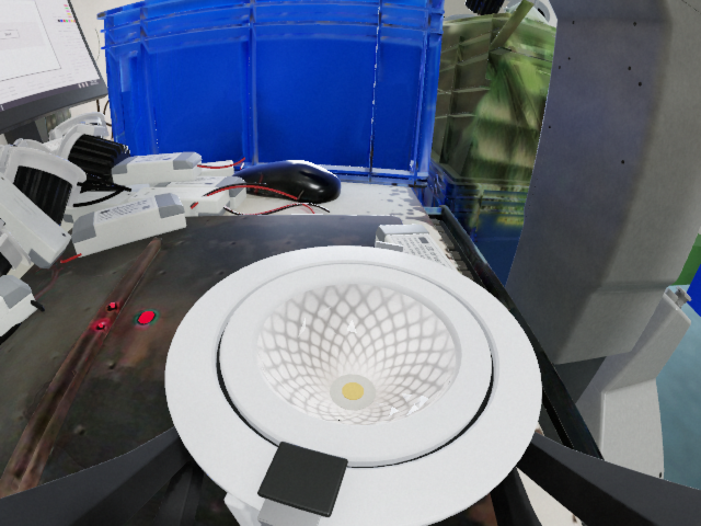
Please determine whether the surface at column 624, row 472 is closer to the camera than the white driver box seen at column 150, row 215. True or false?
true

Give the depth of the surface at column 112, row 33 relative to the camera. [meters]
roughly 0.306 meters

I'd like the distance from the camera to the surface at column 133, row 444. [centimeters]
roughly 11.4 centimeters

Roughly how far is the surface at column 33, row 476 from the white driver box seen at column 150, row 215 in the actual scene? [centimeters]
roughly 20.0 centimeters

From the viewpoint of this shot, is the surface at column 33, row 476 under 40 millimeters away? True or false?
false

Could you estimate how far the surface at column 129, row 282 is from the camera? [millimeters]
roughly 193 millimeters

